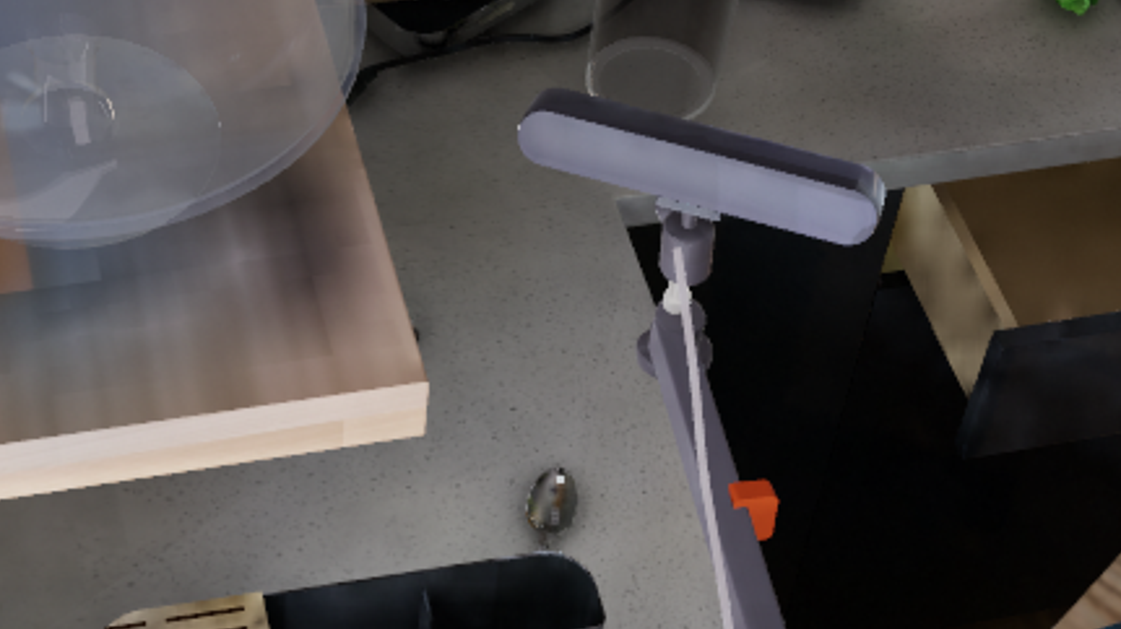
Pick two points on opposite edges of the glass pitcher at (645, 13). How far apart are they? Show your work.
Real size: about 10.9 cm
Endpoints: (595, 1), (730, 34)
Size in pixels = sqrt((730 - 595)^2 + (34 - 1)^2) = 139 px
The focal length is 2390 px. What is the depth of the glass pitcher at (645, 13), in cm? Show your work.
Distance = focal length * real size / size in pixels = 2390 * 10.9 / 139 = 187.4 cm
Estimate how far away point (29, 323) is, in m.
1.09
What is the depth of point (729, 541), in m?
1.11
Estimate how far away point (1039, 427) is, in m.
1.96
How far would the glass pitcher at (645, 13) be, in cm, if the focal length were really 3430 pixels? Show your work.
Distance = focal length * real size / size in pixels = 3430 * 10.9 / 139 = 269.0 cm
